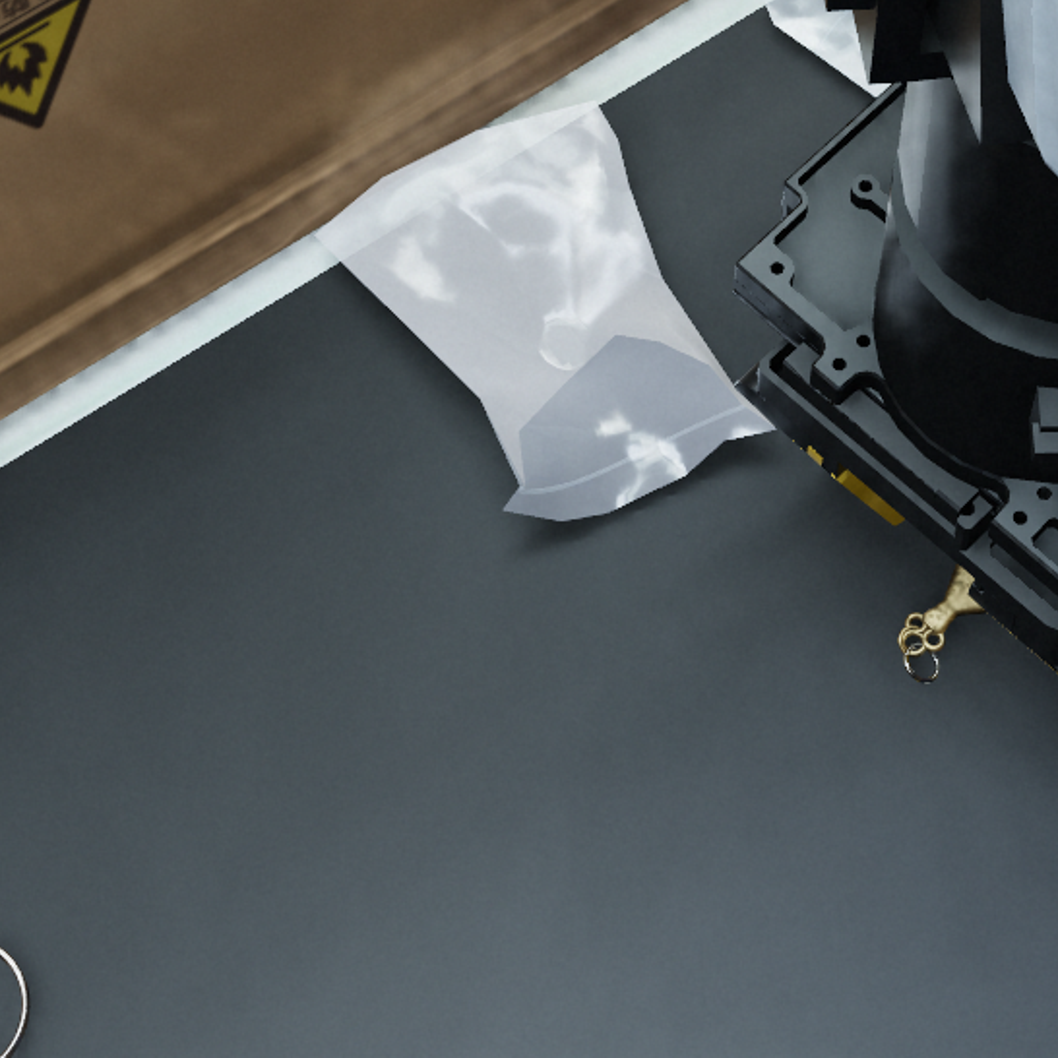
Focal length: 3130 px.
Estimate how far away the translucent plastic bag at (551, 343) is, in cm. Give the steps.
True span ≈ 8.7 cm
Endpoints: (444, 147), (636, 497)
Apparent span = √((636 − 444)² + (497 − 147)²) = 399 px
Distance = focal length × true span / apparent span = 3130 × 8.7 / 399 = 68.2 cm
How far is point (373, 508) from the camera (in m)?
0.63
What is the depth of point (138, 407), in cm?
64.7
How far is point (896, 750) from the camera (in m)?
0.60
